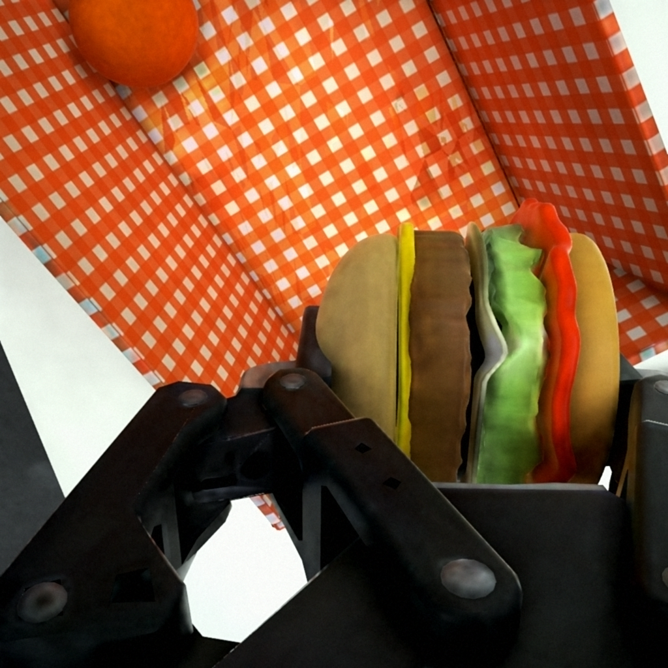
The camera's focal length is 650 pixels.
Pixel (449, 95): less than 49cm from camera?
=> yes
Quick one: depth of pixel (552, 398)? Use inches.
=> 5
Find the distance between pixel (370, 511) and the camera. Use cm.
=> 9
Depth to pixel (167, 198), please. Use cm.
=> 27
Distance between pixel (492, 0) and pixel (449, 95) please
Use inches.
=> 2
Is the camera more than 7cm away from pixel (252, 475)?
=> yes
